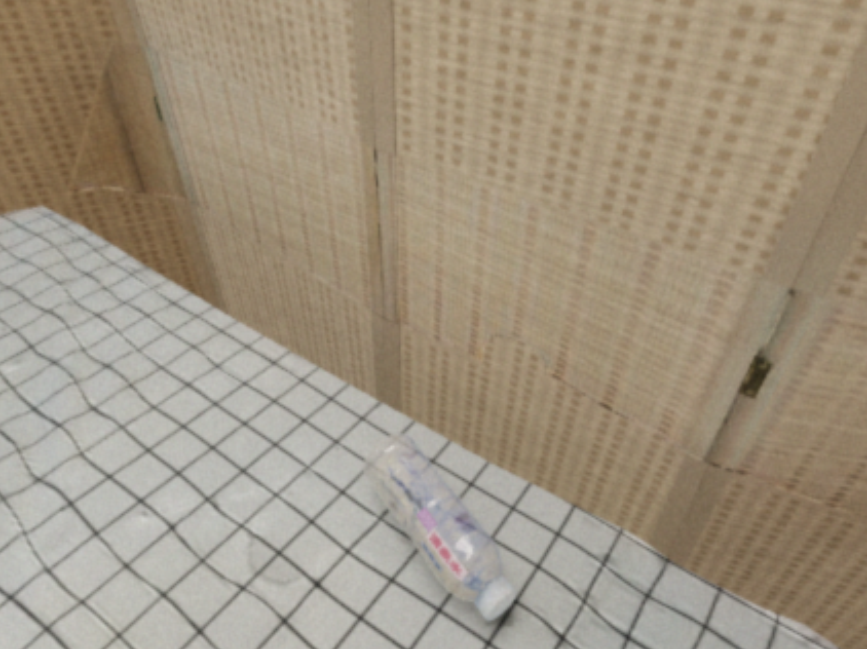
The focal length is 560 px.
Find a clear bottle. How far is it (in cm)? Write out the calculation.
Location: (413, 477)
Opposite edges: (375, 445), (486, 585)
Size in the image = √((486 - 375)² + (585 - 445)²) = 179 px
Physical size ≈ 16.0 cm
Depth = focal length · physical size / size in the image = 560 · 16.0 / 179 = 50.1 cm
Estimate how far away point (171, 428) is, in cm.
59.4
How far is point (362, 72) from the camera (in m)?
0.669
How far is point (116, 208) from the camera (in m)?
1.152
